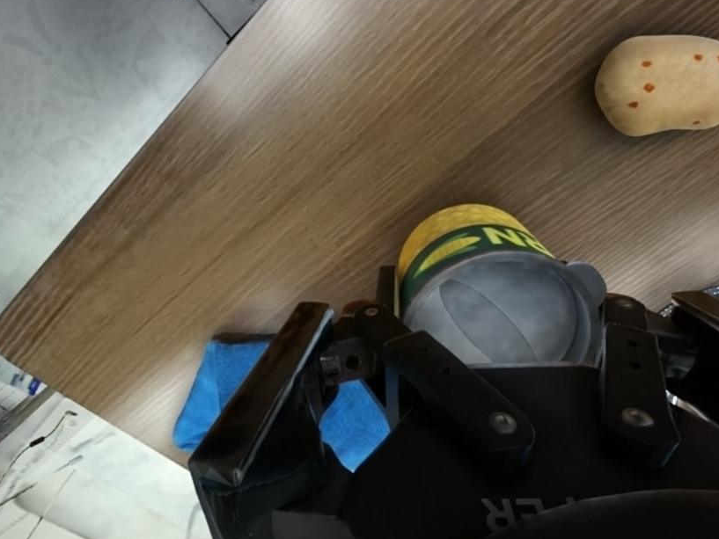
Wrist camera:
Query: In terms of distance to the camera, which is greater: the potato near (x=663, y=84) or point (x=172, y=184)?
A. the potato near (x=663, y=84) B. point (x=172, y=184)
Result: B
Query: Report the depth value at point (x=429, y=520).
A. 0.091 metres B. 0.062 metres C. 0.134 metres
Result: B
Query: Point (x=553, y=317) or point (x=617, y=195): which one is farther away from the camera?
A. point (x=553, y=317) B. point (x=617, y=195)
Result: B
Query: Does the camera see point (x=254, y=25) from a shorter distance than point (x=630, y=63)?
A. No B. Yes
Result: A
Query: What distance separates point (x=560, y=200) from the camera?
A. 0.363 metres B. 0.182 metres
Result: B
